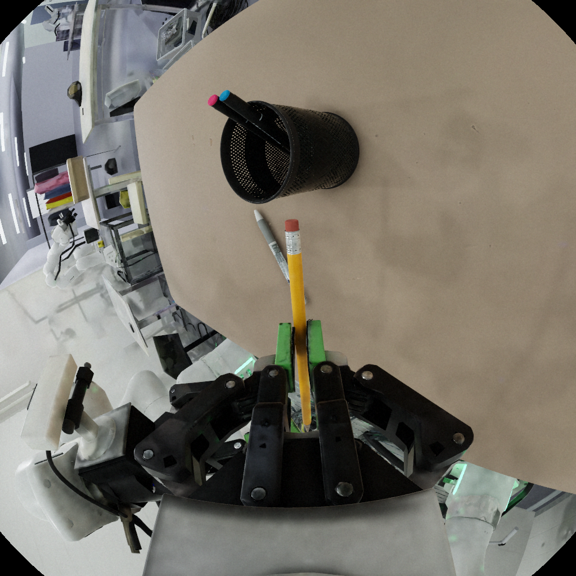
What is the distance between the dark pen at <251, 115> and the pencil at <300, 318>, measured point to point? Somewhere around 14.6 cm.
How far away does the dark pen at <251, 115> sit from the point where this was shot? The dark pen at <251, 115> sits about 15.8 cm away.
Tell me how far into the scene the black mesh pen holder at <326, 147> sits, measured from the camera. 18.0 cm or so.
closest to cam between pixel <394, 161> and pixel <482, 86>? That's pixel <482, 86>.
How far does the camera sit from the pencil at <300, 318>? Roughly 14.5 cm from the viewpoint.
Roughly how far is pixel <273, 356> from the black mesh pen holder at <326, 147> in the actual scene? approx 15.7 cm
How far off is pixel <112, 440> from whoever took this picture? Roughly 13.3 cm.
